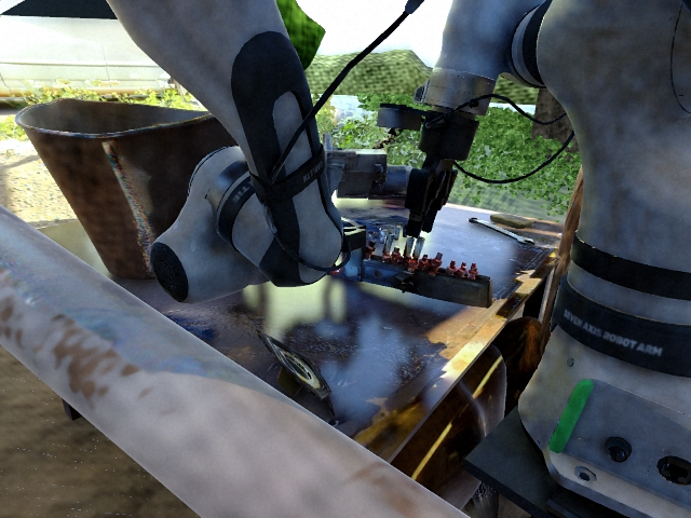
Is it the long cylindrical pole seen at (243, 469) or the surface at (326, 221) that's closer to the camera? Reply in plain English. It's the long cylindrical pole seen at (243, 469).
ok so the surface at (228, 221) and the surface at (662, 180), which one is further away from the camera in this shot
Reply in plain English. The surface at (228, 221) lies farther out.
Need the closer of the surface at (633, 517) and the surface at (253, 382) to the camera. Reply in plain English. Going with the surface at (253, 382).
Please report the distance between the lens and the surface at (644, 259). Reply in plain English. Approximately 11.8 inches.
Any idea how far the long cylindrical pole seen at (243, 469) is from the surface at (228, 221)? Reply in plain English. Estimated: 10.3 inches.
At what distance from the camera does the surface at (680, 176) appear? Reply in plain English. 11.5 inches, roughly.
